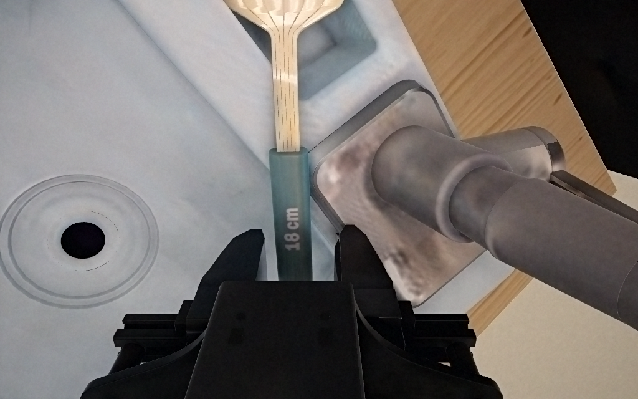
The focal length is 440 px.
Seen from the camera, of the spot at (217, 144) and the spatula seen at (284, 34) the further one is the spot at (217, 144).
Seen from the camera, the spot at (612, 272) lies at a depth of 3 in.
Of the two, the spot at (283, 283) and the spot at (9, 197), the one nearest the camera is the spot at (283, 283).
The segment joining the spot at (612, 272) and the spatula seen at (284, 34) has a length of 4 in.
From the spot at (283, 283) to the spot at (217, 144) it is 5 in.
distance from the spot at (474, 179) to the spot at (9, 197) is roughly 7 in
